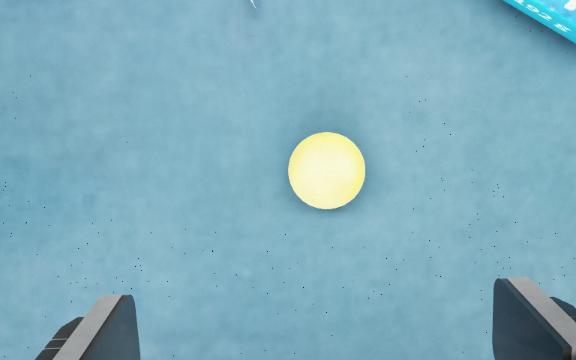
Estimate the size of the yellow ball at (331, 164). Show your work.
Actual span ≈ 5.0 cm
Edge pixels: (299, 197), (353, 143)
Span in pixels = sqrt((353 - 299)^2 + (197 - 143)^2) = 76 px
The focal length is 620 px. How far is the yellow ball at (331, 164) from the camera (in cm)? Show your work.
Distance = focal length * actual span / span in pixels = 620 * 5.0 / 76 = 40.8 cm
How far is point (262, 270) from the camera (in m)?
0.446
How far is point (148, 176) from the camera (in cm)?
44.5
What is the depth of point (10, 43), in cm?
44.2
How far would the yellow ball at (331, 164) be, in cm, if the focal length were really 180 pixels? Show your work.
Distance = focal length * actual span / span in pixels = 180 * 5.0 / 76 = 11.8 cm
